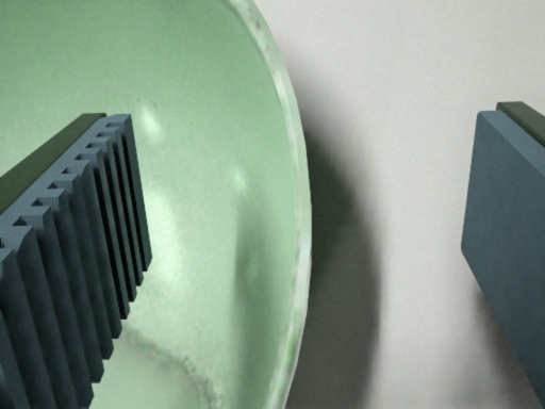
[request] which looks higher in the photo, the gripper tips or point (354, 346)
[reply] the gripper tips
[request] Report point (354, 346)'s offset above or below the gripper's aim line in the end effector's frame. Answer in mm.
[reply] down: 55 millimeters
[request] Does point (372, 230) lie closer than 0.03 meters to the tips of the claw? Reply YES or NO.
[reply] NO
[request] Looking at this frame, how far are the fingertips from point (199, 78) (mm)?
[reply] 59 millimeters
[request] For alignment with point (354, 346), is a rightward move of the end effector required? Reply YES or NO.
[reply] YES
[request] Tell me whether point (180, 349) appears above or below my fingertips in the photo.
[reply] below
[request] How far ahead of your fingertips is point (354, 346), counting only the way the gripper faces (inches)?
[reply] 1.2 inches
